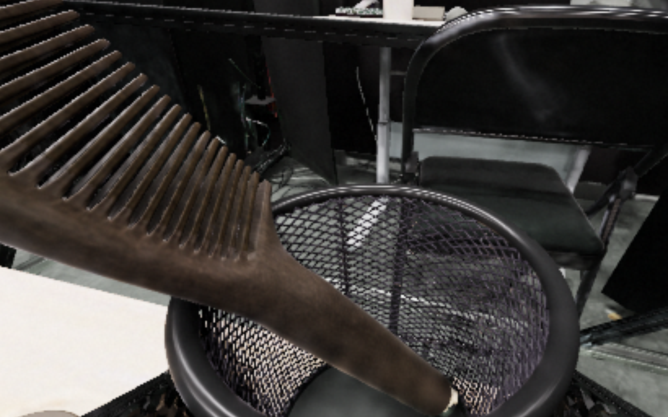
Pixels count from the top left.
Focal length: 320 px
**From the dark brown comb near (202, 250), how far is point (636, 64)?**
My estimate is 534 mm.

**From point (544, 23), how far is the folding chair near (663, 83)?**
My estimate is 195 mm.

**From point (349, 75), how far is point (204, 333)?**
My estimate is 1754 mm.

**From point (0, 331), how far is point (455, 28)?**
My estimate is 476 mm.

